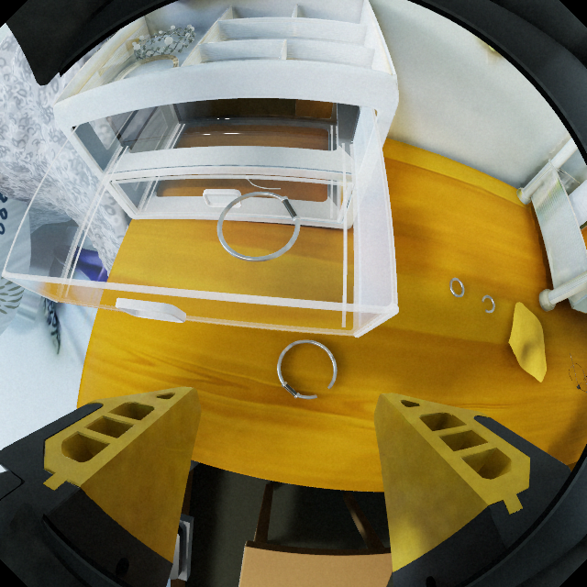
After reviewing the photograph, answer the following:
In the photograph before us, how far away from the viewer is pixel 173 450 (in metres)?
0.068

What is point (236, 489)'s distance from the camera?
784 mm

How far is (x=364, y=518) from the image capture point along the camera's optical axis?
1.889 ft

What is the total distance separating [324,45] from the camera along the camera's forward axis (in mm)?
129

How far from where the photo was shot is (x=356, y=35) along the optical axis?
0.487 feet

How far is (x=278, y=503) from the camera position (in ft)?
2.530

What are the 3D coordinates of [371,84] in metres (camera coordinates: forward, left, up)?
(0.109, -0.040, 0.109)

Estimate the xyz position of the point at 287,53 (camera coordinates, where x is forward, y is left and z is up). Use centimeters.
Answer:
(13.7, 0.4, 16.6)

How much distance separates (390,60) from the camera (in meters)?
0.105

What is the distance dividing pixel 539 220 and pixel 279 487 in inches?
40.37

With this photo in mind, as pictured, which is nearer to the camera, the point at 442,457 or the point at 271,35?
the point at 442,457

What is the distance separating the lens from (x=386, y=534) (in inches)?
28.43

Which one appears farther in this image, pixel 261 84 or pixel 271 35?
pixel 271 35

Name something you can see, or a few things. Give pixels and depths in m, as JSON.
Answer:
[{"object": "large silver open ring", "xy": [290, 388], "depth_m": 0.206}, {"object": "pearl bead bracelet", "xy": [180, 50], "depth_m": 0.146}, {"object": "white shelf rack", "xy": [556, 232], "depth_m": 0.222}, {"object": "yellow cloth", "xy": [535, 362], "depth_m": 0.208}]

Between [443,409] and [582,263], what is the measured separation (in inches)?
11.74

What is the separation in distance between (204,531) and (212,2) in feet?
4.388

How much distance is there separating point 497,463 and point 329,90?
0.550ft

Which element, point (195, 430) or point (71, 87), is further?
point (71, 87)
